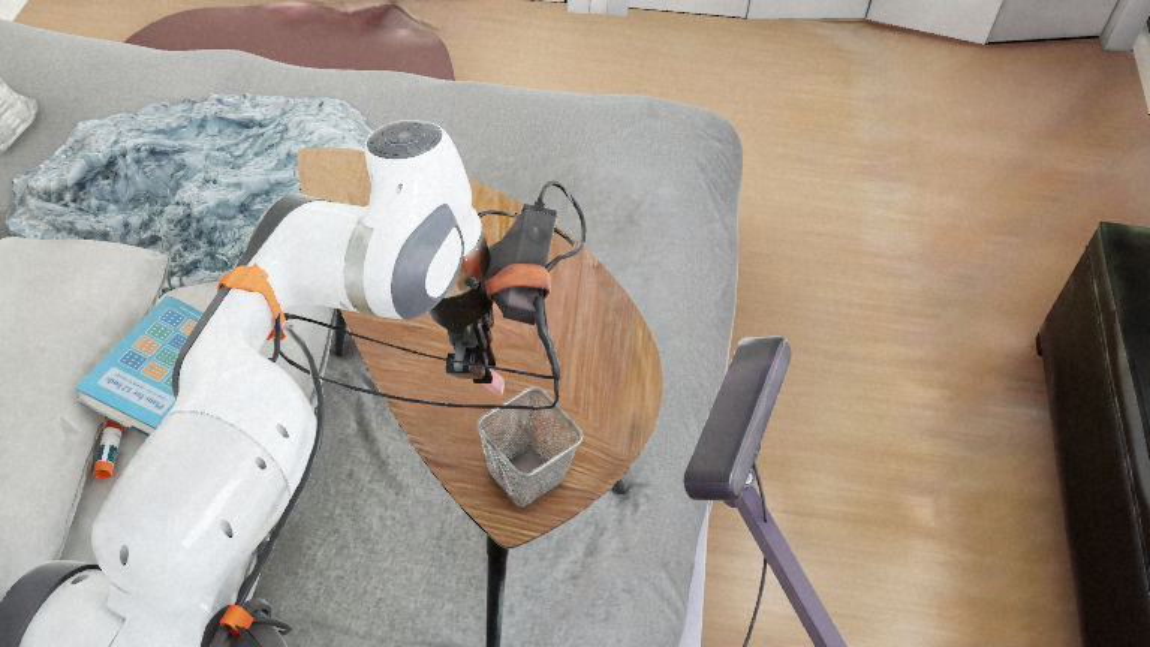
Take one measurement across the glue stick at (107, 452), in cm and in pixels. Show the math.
True size ≈ 7.8 cm
Endpoints: (101, 477), (113, 428)
Size in pixels = √((113 - 101)² + (477 - 428)²) = 50 px
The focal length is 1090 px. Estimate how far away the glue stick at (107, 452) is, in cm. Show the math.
Distance = focal length × true size / size in pixels = 1090 × 7.8 / 50 = 170.0 cm
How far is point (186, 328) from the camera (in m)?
1.815
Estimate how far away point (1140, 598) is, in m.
2.032
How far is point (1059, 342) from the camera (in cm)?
260.6
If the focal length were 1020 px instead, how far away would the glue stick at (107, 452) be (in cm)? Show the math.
Distance = focal length × true size / size in pixels = 1020 × 7.8 / 50 = 159.1 cm
